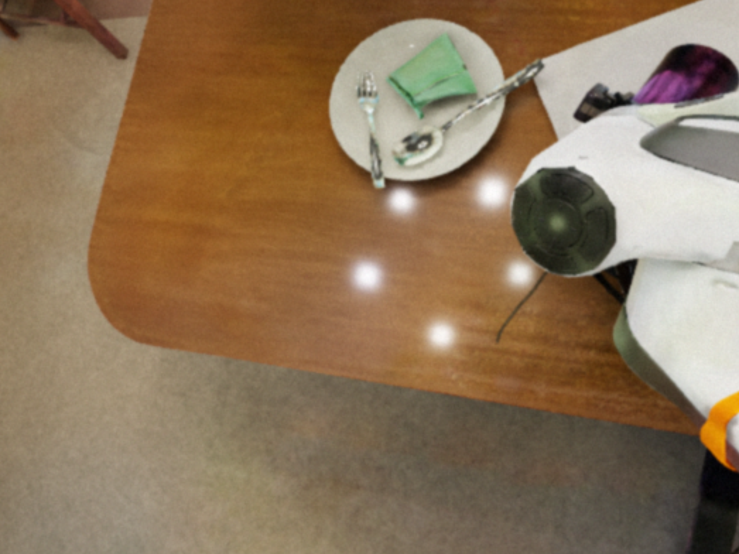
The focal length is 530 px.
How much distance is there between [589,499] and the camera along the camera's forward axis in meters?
1.26

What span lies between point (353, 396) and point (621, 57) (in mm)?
1040

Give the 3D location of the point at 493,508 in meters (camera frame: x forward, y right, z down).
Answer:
(1.302, 0.304, 0.564)

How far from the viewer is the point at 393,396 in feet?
4.62

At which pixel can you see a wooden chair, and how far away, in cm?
[81,14], 163.3 cm

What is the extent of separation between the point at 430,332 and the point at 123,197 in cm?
47.4

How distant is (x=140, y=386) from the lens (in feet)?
5.16

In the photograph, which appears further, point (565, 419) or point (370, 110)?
point (565, 419)

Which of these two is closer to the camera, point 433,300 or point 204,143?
point 433,300

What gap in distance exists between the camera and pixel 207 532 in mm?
1442

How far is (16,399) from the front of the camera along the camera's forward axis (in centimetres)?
165.7

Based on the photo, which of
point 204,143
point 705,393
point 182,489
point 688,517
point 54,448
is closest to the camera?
point 705,393

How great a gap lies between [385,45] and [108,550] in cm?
153.2

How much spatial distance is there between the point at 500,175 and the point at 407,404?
880 millimetres

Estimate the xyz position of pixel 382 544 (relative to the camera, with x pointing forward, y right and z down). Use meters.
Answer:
(1.340, 0.032, 0.673)

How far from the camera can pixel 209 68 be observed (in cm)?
76.8

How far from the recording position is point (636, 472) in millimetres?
1252

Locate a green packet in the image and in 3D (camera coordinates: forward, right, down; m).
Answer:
(426, 72), at (0.661, 0.070, -0.254)

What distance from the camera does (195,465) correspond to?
148.7cm

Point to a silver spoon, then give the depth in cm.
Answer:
[407, 154], 66.6 cm

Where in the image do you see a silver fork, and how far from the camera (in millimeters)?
(375,149), 653 millimeters
